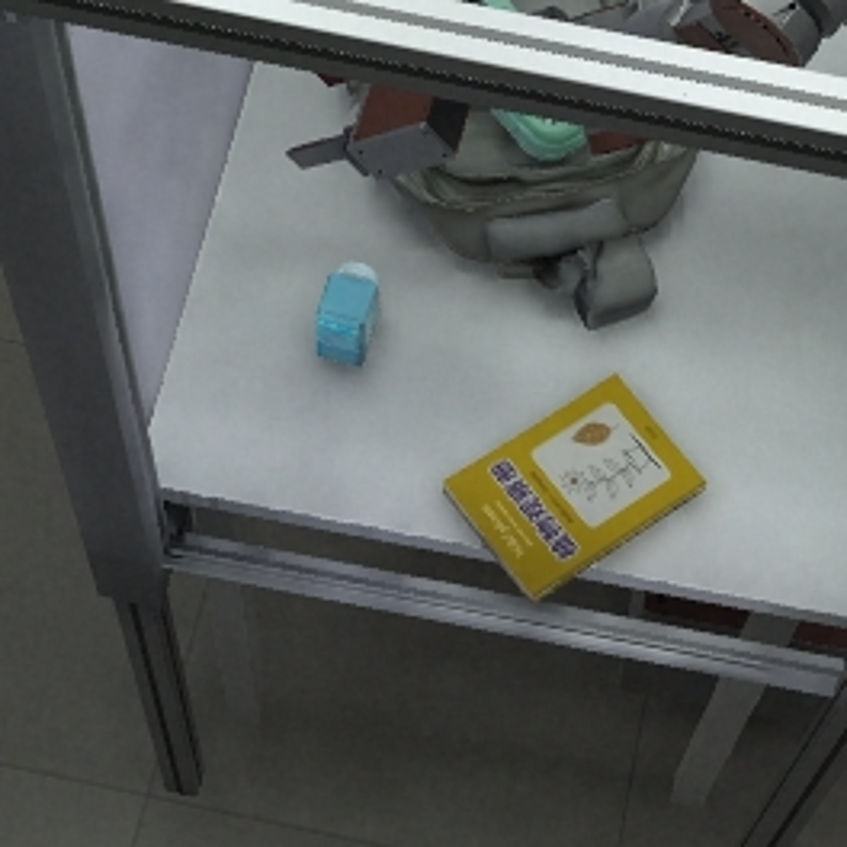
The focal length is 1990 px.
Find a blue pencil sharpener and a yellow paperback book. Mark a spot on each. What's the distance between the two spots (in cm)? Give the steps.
Blue pencil sharpener: pixel (357, 299), depth ≈ 189.1 cm
Yellow paperback book: pixel (537, 511), depth ≈ 187.9 cm
Difference across the image ≈ 26.4 cm
Depth difference = 189.1 − 187.9 = 1.2 cm
Total distance = √(difference across the image² + depth difference²) = √(26.4² + 1.2²) = 26.4 cm
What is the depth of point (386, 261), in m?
2.003
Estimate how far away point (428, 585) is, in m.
1.910
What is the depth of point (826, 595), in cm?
187.6
